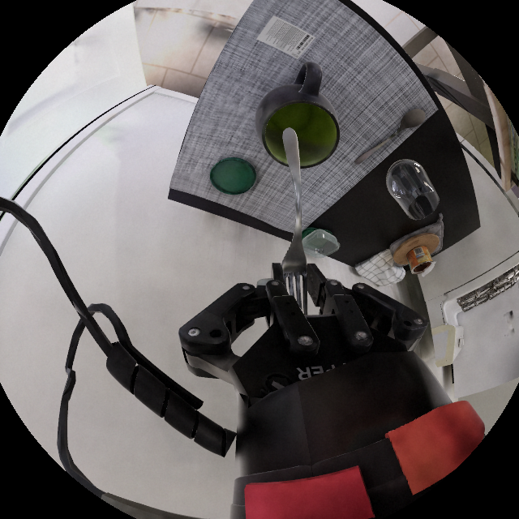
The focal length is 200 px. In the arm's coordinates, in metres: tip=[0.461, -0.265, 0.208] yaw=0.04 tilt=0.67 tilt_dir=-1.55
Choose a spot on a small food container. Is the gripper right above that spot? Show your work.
Small food container: pixel (324, 244)
Spot straight below the gripper: (279, 144)
Gap right in the image ≈ 0.154 m
Gap up in the image ≈ -0.276 m
Image right, in the arm's axes = (cos(yaw), sin(yaw)) = (cos(0.04), sin(0.04)) = (0.999, 0.040)
Image up, in the arm's axes = (-sin(yaw), cos(yaw)) = (-0.040, 0.999)
Move = gap right × image right + gap up × image up = 0.154 × (0.999, 0.040) + (-0.276) × (-0.040, 0.999) = (0.165, -0.270) m
Target = tip + move = (0.461, -0.265) + (0.165, -0.270) = (0.626, -0.535) m
Distance to move = √(0.165² + (-0.270)²) = 0.316 m
Lined up (within 0.02 m)? 0.316 ≥ 0.02, so no
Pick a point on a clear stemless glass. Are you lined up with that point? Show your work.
Clear stemless glass: pixel (410, 198)
Spot straight below the gripper: (279, 144)
Gap right in the image ≈ 0.215 m
Gap up in the image ≈ -0.002 m
Image right, in the arm's axes = (cos(yaw), sin(yaw)) = (cos(0.04), sin(0.04)) = (0.999, 0.040)
Image up, in the arm's axes = (-sin(yaw), cos(yaw)) = (-0.040, 0.999)
Move = gap right × image right + gap up × image up = 0.215 × (0.999, 0.040) + (-0.002) × (-0.040, 0.999) = (0.215, 0.007) m
Target = tip + move = (0.461, -0.265) + (0.215, 0.007) = (0.676, -0.258) m
Distance to move = √(0.215² + 0.007²) = 0.215 m
Lined up (within 0.02 m)? 0.215 ≥ 0.02, so no
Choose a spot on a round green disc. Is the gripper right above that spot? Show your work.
Round green disc: pixel (238, 181)
Spot straight below the gripper: (279, 144)
Gap right in the image ≈ -0.073 m
Gap up in the image ≈ -0.082 m
Image right, in the arm's axes = (cos(yaw), sin(yaw)) = (cos(0.04), sin(0.04)) = (0.999, 0.040)
Image up, in the arm's axes = (-sin(yaw), cos(yaw)) = (-0.040, 0.999)
Move = gap right × image right + gap up × image up = -0.073 × (0.999, 0.040) + (-0.082) × (-0.040, 0.999) = (-0.070, -0.085) m
Target = tip + move = (0.461, -0.265) + (-0.070, -0.085) = (0.391, -0.350) m
Distance to move = √((-0.070)² + (-0.085)²) = 0.110 m
Lined up (within 0.02 m)? 0.110 ≥ 0.02, so no
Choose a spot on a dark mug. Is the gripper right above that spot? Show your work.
Dark mug: pixel (315, 110)
Spot straight below the gripper: (279, 144)
Gap right in the image ≈ 0.046 m
Gap up in the image ≈ 0.074 m
Image right, in the arm's axes = (cos(yaw), sin(yaw)) = (cos(0.04), sin(0.04)) = (0.999, 0.040)
Image up, in the arm's axes = (-sin(yaw), cos(yaw)) = (-0.040, 0.999)
Move = gap right × image right + gap up × image up = 0.046 × (0.999, 0.040) + 0.074 × (-0.040, 0.999) = (0.043, 0.076) m
Target = tip + move = (0.461, -0.265) + (0.043, 0.076) = (0.504, -0.189) m
Distance to move = √(0.043² + 0.076²) = 0.087 m
Lined up (within 0.02 m)? 0.087 ≥ 0.02, so no
